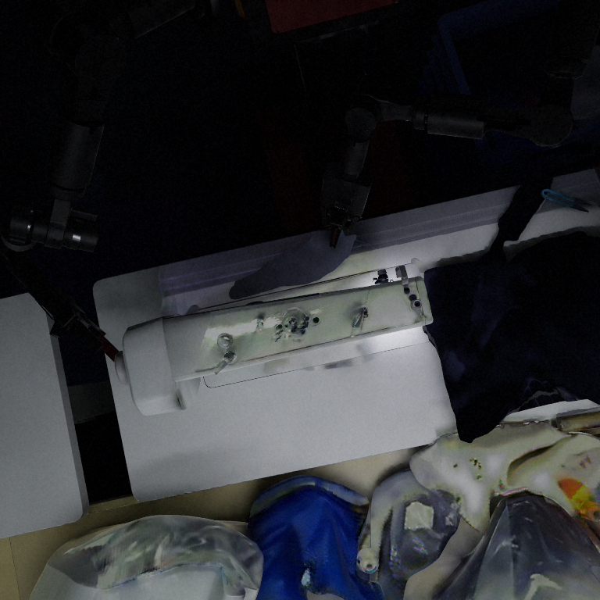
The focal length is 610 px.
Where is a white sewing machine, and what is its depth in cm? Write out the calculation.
Position in the image: (264, 349)
Endpoints: (127, 375), (426, 292)
Size in the image = √((426 − 127)² + (375 − 292)²) = 310 px
Actual size ≈ 59.8 cm
Depth = focal length × actual size ÷ size in the image = 610 × 59.8 ÷ 310 = 117.7 cm
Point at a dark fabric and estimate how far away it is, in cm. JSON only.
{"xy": [533, 326], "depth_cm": 128.6}
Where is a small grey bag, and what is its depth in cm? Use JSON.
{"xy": [403, 526], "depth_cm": 136.3}
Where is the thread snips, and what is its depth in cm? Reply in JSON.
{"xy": [578, 202], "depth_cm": 138.6}
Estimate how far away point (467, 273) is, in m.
1.36
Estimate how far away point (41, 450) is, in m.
1.43
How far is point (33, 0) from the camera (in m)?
0.94
